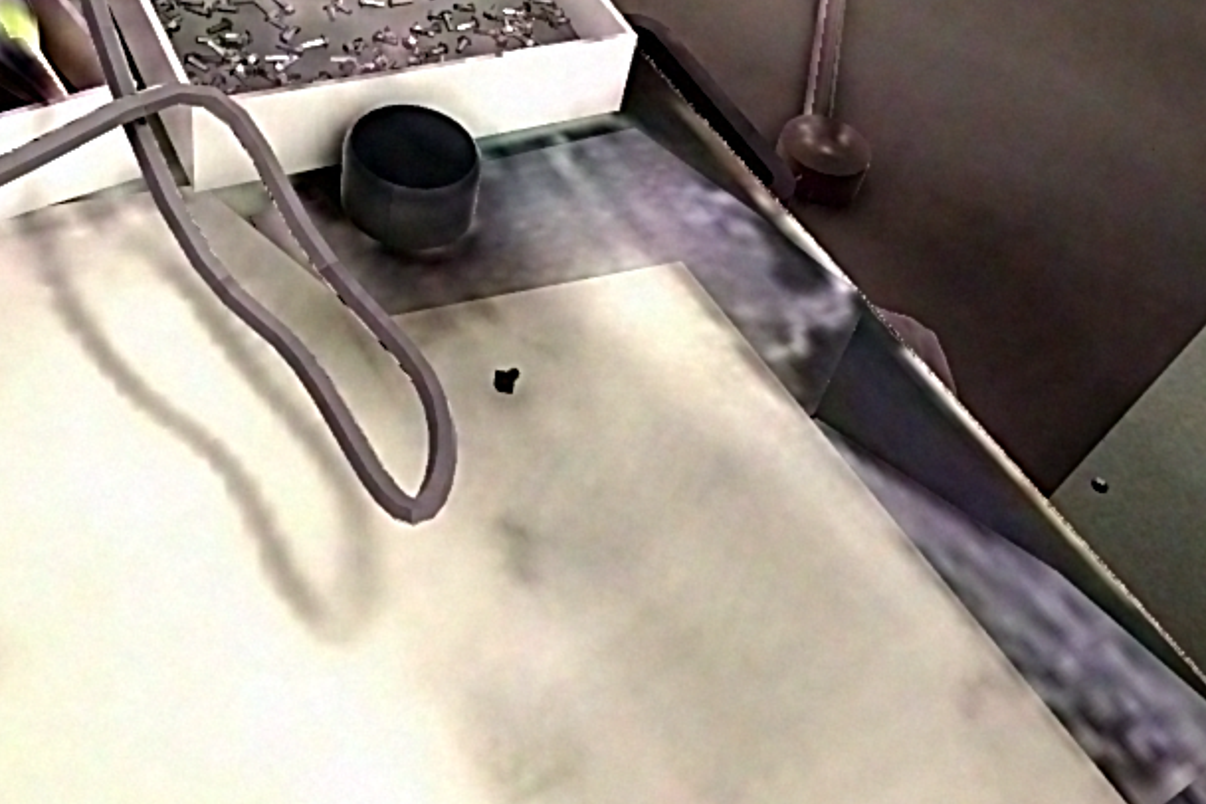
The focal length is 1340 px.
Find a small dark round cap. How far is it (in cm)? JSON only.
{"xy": [424, 189], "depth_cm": 27.9}
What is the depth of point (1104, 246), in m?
1.489
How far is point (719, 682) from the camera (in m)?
0.234
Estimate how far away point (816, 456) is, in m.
0.277
